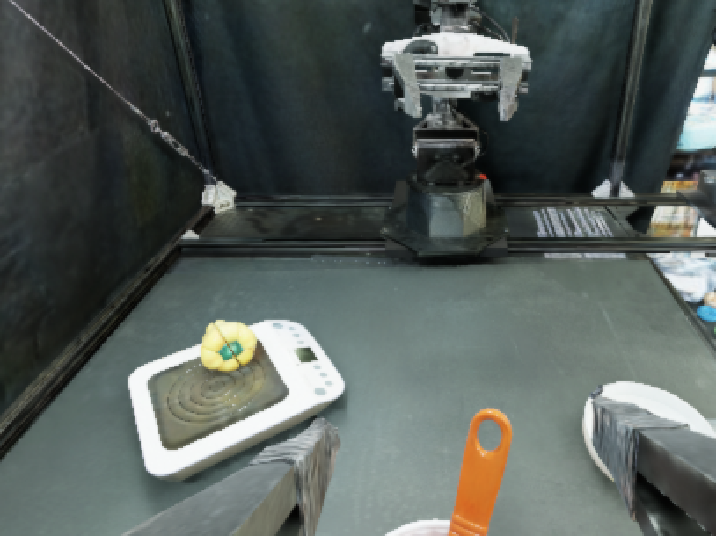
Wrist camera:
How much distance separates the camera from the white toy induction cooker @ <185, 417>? 506 mm
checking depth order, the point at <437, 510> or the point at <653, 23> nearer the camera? the point at <437, 510>
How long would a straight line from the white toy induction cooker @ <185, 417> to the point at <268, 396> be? 73 mm
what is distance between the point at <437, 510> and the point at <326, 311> 309 mm
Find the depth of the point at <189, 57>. 848 mm
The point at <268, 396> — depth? 515 mm
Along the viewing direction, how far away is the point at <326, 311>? 679 mm
